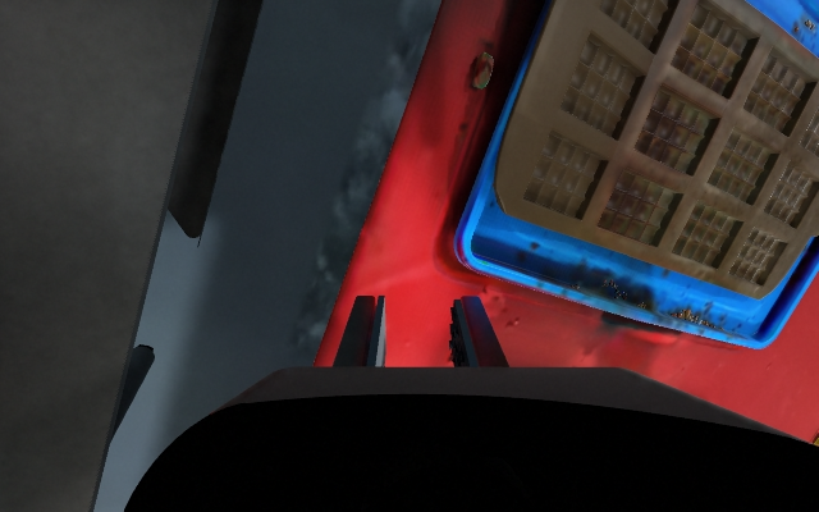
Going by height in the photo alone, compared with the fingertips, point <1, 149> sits higher.
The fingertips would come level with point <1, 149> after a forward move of 28 millimeters.
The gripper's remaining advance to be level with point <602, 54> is 55 millimeters.
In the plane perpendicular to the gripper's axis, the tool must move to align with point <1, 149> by 140 millimeters left and 51 millimeters up.
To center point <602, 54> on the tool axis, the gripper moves 69 millimeters right and 83 millimeters up.
